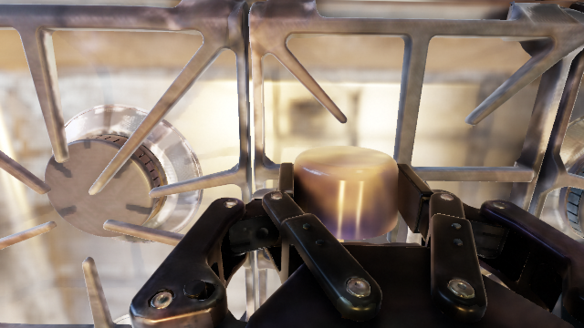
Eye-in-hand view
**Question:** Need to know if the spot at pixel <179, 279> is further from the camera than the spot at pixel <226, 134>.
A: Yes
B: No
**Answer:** B

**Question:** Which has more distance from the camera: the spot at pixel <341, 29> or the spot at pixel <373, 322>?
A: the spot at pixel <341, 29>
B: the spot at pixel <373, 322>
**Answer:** A

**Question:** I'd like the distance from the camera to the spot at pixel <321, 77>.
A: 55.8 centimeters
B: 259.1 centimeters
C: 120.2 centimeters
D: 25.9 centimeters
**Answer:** D

